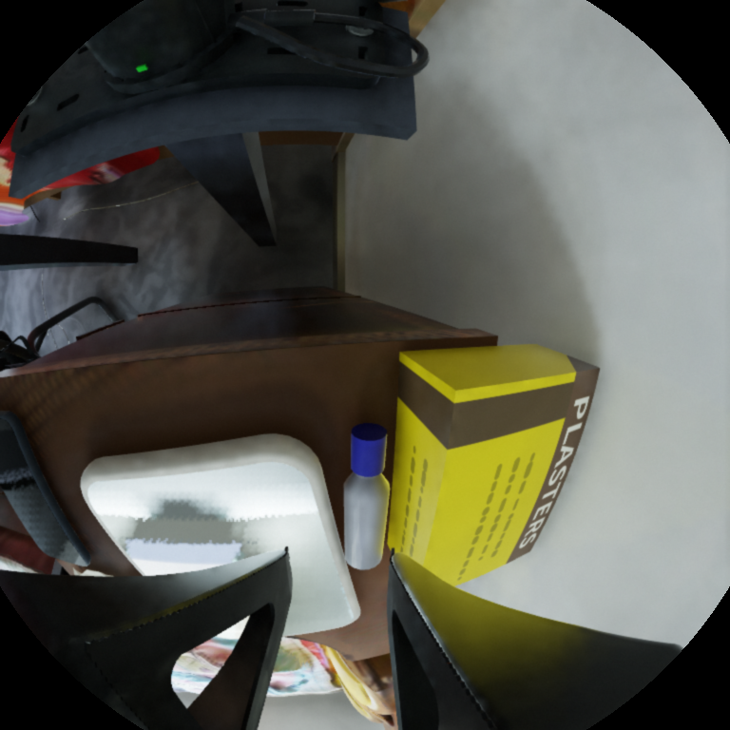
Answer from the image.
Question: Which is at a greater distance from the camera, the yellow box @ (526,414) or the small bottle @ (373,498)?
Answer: the small bottle

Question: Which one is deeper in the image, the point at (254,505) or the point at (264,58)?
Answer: the point at (254,505)

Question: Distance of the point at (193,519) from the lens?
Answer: about 0.127 m

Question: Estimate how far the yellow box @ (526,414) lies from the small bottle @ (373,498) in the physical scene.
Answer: about 0.086 m

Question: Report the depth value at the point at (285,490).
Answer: about 0.136 m

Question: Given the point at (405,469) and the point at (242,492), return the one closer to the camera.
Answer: the point at (242,492)

